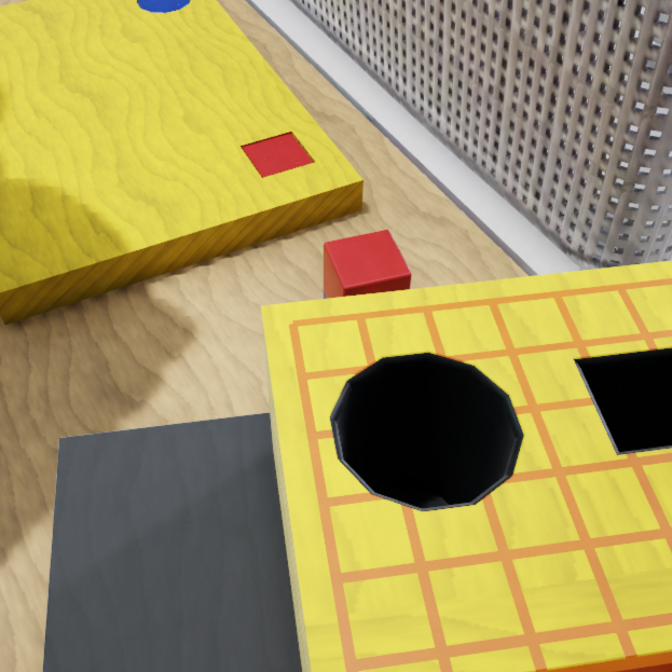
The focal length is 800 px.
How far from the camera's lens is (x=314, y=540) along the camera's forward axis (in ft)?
0.289

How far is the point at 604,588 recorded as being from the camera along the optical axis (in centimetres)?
8.5

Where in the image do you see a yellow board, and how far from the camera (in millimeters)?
(45, 152), 249 millimeters

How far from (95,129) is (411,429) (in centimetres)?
18.3

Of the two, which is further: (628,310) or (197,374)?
(197,374)

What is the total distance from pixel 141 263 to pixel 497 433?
0.476 ft

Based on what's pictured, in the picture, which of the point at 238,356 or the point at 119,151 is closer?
the point at 238,356

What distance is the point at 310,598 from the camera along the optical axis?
0.275 feet

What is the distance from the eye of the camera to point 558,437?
9.8cm

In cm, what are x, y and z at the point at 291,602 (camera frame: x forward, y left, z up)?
(12.0, 0.7, -4.0)

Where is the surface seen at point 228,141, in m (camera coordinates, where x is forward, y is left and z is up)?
(0.254, 0.034, 0.061)

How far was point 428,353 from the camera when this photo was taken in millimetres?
106

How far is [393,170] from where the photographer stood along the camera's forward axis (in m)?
0.264

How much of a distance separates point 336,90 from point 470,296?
7.92 inches

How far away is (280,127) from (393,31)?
0.051 meters

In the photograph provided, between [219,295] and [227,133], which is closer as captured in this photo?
[219,295]

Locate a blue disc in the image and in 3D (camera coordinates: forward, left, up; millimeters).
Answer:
(148,1), at (313, 73, 130)

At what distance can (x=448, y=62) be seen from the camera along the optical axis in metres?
0.247

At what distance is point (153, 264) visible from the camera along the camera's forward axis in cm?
22.7
